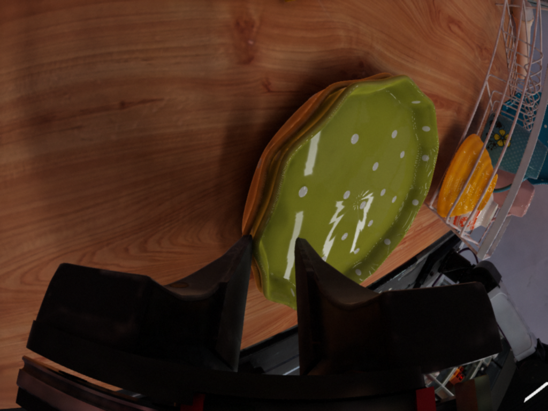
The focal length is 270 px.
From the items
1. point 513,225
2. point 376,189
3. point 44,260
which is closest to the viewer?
point 44,260

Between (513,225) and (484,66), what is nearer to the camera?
(484,66)

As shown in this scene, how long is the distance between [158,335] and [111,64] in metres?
0.112

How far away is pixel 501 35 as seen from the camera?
0.291m

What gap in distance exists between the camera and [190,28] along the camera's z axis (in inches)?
4.03

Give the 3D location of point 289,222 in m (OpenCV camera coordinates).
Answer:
(0.010, 0.011, 0.170)

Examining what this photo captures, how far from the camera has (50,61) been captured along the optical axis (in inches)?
2.92

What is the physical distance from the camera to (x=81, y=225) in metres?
0.117

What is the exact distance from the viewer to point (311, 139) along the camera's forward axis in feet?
0.479

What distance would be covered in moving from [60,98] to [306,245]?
13.5 cm

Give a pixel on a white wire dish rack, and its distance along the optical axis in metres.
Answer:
(483,250), 0.231 metres

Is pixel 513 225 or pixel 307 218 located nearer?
pixel 307 218

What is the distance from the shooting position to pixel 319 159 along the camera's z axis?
157mm

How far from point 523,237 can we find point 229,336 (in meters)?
0.928

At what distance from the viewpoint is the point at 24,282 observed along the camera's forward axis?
0.106 meters

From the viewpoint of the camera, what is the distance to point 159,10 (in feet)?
0.296

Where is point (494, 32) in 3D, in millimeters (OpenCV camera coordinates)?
(359, -282, 268)

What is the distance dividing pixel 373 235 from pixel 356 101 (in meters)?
0.142
